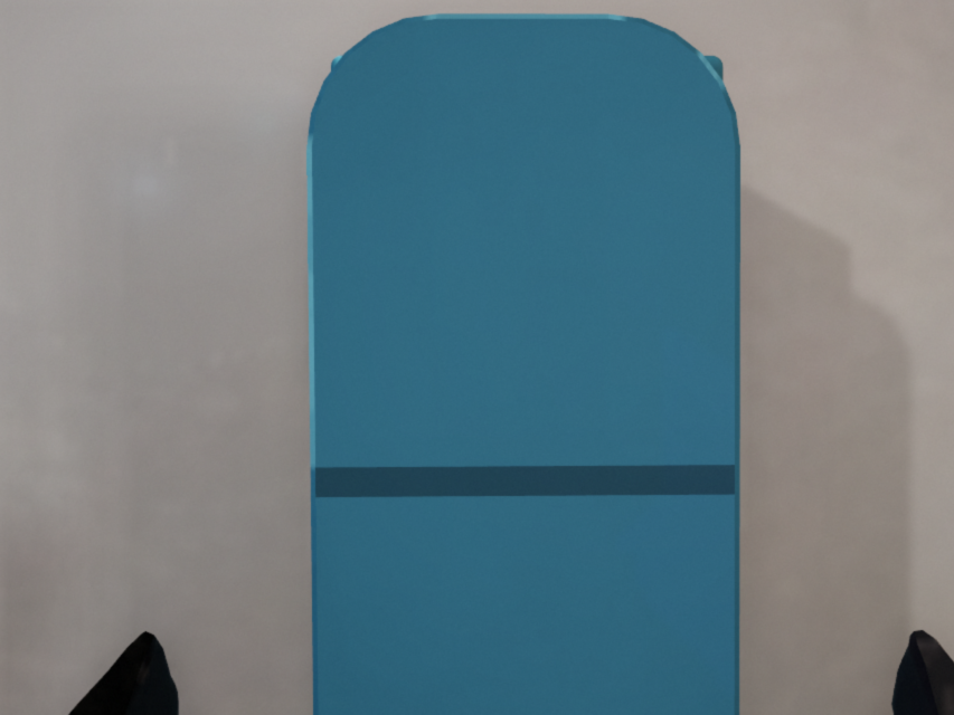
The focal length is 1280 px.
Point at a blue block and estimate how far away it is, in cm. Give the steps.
Pixel: (555, 475)
Endpoints: (308, 364), (740, 364)
Size in pixels = 740 - 308 = 432 px
True size ≈ 2.8 cm
Distance = focal length * true size / size in pixels = 1280 * 2.8 / 432 = 8.3 cm
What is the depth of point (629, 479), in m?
0.08
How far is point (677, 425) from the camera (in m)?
0.08
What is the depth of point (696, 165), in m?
0.08
